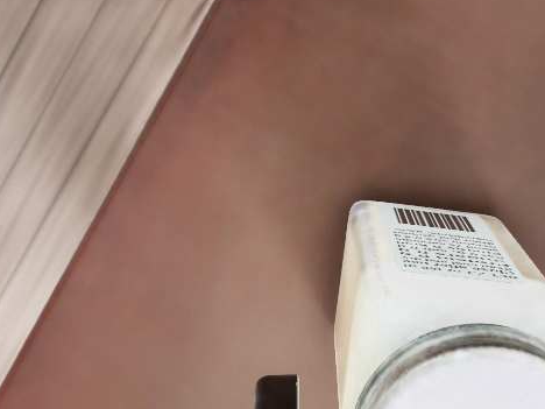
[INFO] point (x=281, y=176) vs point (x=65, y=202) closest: point (x=281, y=176)
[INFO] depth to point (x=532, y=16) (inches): 9.8
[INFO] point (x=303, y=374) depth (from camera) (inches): 10.8
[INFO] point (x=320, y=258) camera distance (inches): 10.5
